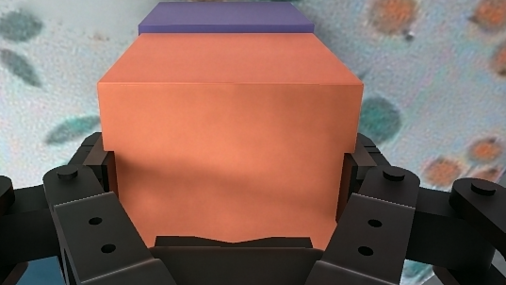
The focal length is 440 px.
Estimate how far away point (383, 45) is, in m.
0.246
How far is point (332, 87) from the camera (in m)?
0.114
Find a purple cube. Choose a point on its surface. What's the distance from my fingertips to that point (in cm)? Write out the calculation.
Where the fingertips would meet: at (225, 145), depth: about 15.2 cm
Purple cube: at (202, 16), depth: about 19.5 cm
Forward = object depth - fingertip depth = 19.5 - 15.2 = 4.3 cm
Right of the fingertips: about -0.8 cm
Down from the fingertips: about -5.6 cm
Distance = sqrt(forward^2 + right^2 + down^2) = sqrt(4.3^2 + (-0.8)^2 + (-5.6)^2) = 7.1 cm
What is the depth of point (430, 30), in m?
0.242
